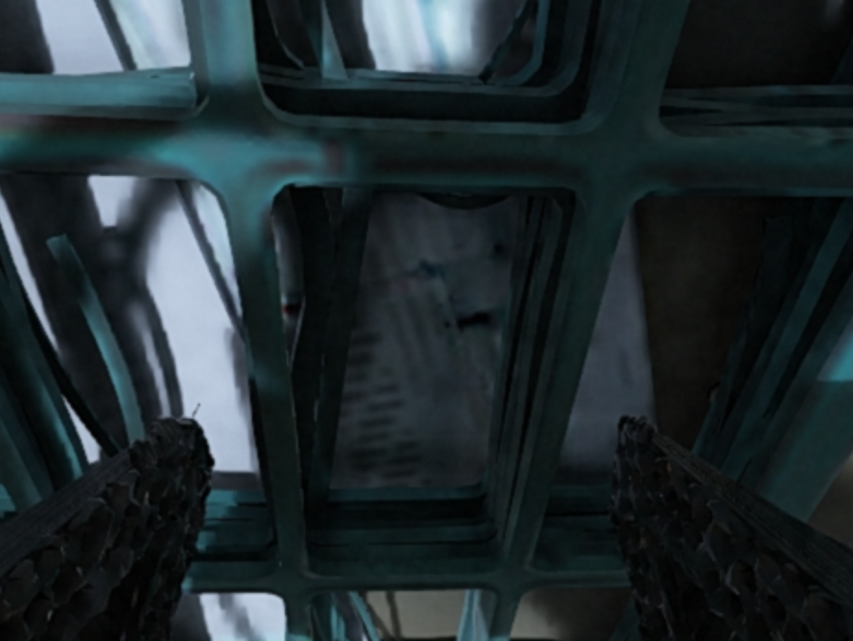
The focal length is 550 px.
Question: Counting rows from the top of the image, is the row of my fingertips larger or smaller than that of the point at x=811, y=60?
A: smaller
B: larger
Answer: B

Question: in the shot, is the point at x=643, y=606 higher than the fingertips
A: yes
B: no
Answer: B

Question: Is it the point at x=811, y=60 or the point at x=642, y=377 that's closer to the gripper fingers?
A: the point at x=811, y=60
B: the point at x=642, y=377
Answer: B

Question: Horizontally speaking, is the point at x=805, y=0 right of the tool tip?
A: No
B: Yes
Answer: B

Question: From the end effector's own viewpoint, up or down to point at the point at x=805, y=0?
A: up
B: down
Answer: A

